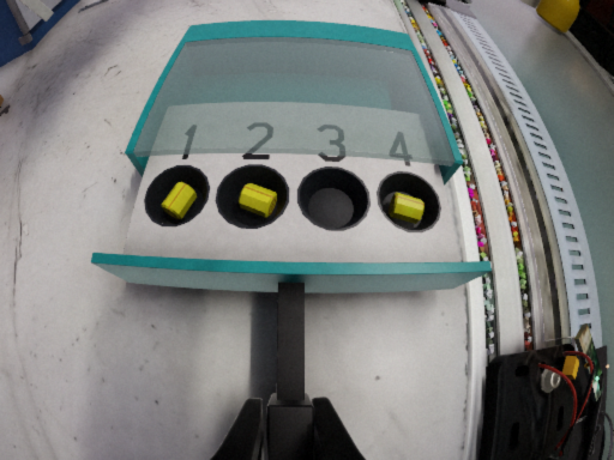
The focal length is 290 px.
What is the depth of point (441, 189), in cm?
11.7
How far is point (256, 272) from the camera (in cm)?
8.6
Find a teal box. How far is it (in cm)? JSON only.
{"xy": [342, 165], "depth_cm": 11.8}
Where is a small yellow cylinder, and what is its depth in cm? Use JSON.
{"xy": [262, 203], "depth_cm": 10.8}
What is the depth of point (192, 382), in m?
0.105
